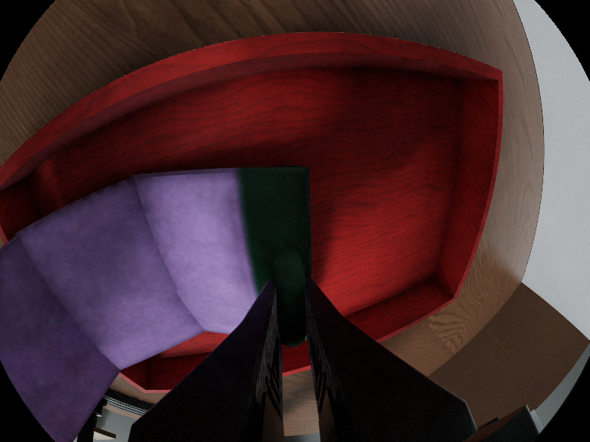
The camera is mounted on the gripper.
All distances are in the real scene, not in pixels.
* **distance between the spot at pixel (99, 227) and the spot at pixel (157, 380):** 0.151 metres
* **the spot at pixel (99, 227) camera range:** 0.081 metres
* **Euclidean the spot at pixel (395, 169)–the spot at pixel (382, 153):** 0.015 metres
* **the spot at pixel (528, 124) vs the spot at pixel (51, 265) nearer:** the spot at pixel (51, 265)
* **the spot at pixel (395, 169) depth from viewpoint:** 0.129 metres
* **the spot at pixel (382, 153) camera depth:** 0.122 metres
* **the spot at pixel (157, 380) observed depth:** 0.138 metres
